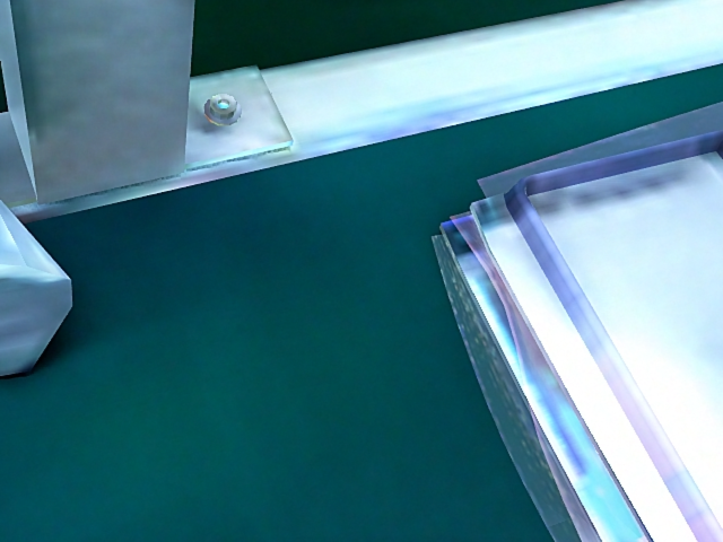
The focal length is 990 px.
the spot at pixel column 34, row 10 depth ... 0.244 m
range to the spot at pixel column 217, row 86 ... 0.342 m
the spot at pixel column 526, row 509 depth (from camera) ... 0.280 m
3D dist the spot at pixel column 34, row 10 to the spot at pixel column 526, row 509 ... 0.187 m
the spot at pixel column 330, row 411 distance to camera ... 0.286 m
the spot at pixel column 53, row 201 range from camera ... 0.308 m
real distance the spot at pixel column 96, row 303 to the spot at pixel column 80, row 98 ... 0.060 m
